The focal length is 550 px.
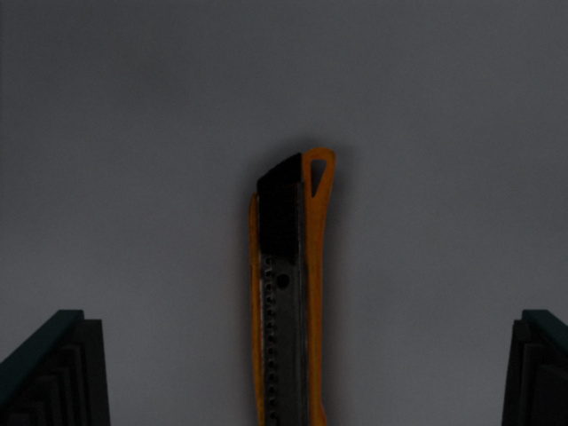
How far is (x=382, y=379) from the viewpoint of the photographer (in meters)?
0.237

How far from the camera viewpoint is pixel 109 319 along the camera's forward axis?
0.249 m

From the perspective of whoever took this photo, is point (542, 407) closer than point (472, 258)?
Yes

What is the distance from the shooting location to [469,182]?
0.233m

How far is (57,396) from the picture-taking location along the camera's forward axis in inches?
2.76

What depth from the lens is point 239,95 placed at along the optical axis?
0.242 meters

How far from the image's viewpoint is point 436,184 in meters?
0.234

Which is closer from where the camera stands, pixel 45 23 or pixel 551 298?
pixel 551 298

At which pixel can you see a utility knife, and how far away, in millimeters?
[273,272], 228 millimeters

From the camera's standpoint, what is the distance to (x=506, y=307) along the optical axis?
23.2 centimetres

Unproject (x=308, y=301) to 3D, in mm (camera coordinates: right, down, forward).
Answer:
(10, 36, 226)

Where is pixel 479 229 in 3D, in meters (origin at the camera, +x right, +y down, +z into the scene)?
(0.083, 0.007, 0.233)

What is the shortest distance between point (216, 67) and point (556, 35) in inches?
5.71

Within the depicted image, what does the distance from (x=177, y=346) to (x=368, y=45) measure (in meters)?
0.157

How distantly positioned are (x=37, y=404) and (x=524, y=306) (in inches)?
8.35

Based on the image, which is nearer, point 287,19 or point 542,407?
point 542,407

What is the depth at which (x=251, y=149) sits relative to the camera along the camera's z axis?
0.242 m

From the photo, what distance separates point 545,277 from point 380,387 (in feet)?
0.276
